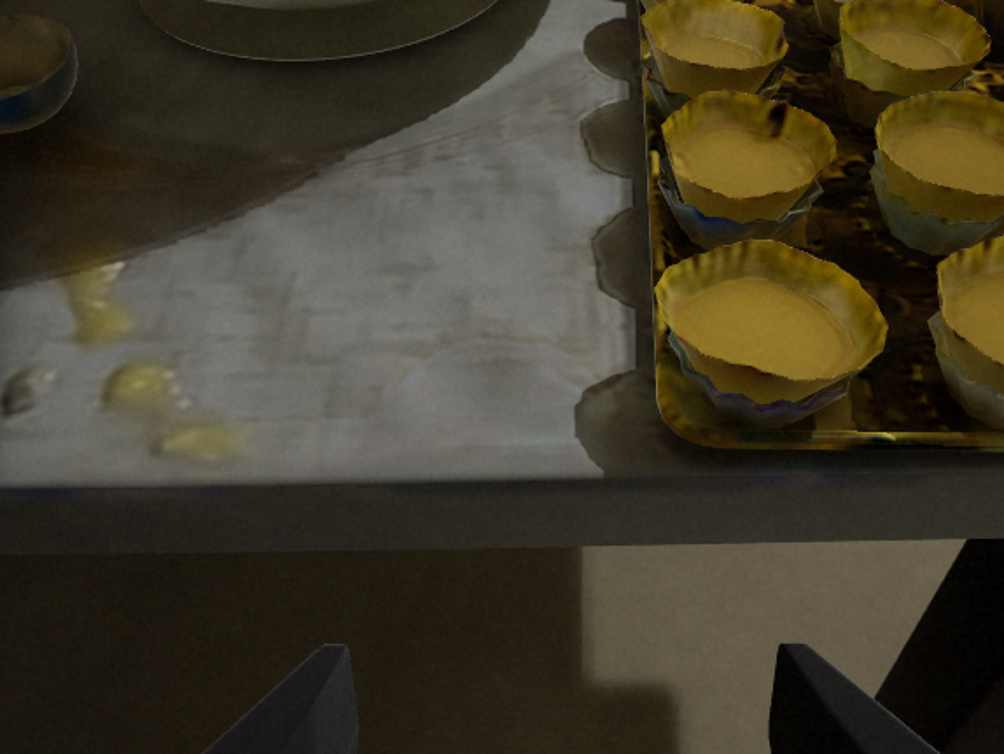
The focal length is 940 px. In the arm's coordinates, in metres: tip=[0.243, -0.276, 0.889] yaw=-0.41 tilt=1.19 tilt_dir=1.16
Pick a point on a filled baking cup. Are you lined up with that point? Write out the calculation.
Filled baking cup: pixel (725, 310)
Where the gripper would land if lowered vertically: below the image
Error right in the image ≈ 0.034 m
Error up in the image ≈ 0.092 m
Image right, in the arm's axes = (cos(yaw), sin(yaw)) = (cos(-0.41), sin(-0.41)) = (0.917, -0.399)
Image up, in the arm's axes = (-sin(yaw), cos(yaw)) = (0.399, 0.917)
Move = error right · image right + error up · image up = 0.034 · (0.917, -0.399) + 0.092 · (0.399, 0.917) = (0.068, 0.071) m
Target = tip + move = (0.243, -0.276) + (0.068, 0.071) = (0.311, -0.205) m
Length of the move = √(0.068² + 0.071²) = 0.098 m
Lined up (within 0.02 m)? 0.098 ≥ 0.02, so no
